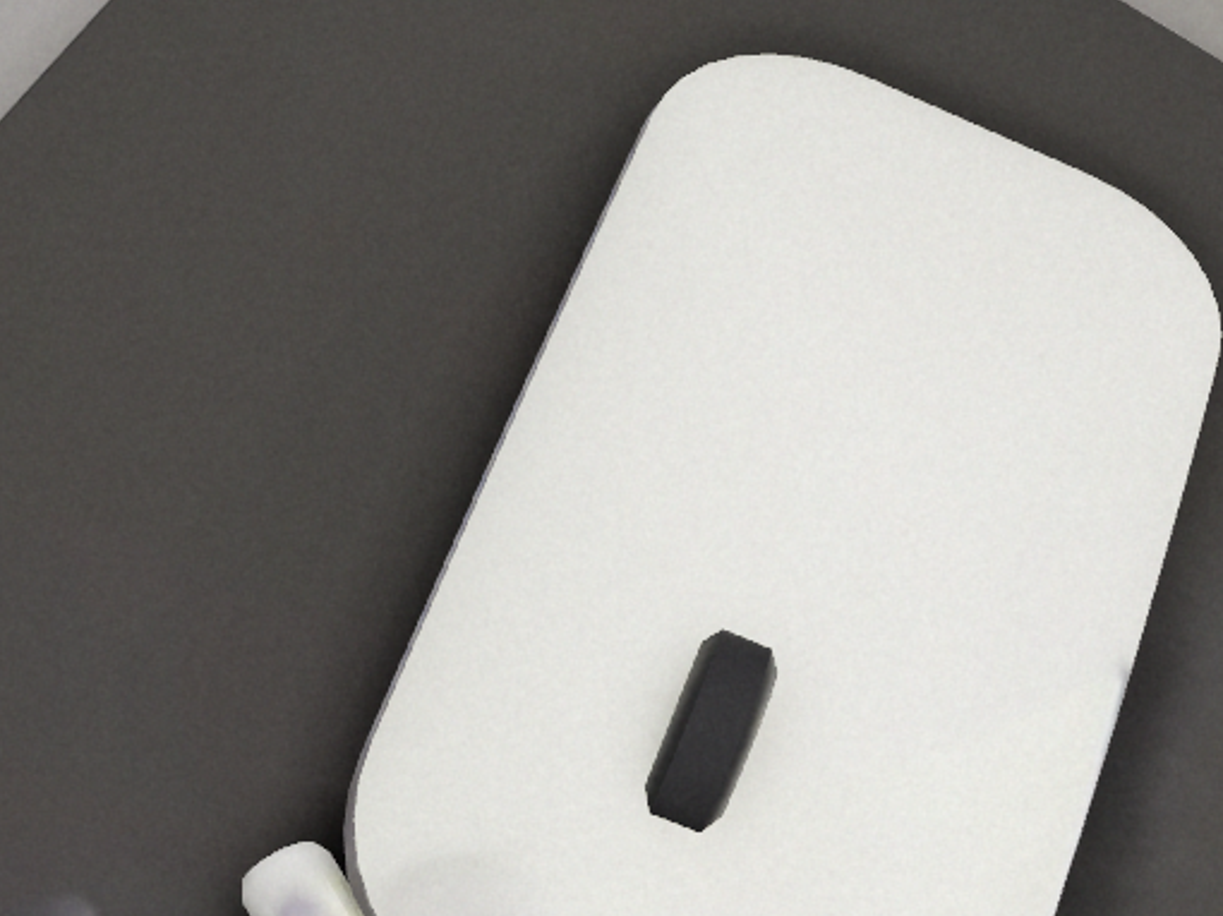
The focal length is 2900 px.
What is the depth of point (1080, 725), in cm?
25.1
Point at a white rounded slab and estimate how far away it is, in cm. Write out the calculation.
Pixel: (780, 684)
Endpoints: (484, 472), (1107, 745)
Apparent size = √((1107 − 484)² + (745 − 472)²) = 680 px
Actual size ≈ 5.8 cm
Distance from the camera = focal length × actual size ÷ apparent size = 2900 × 5.8 ÷ 680 = 24.7 cm
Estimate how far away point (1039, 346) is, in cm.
26.3
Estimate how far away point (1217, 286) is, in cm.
29.8
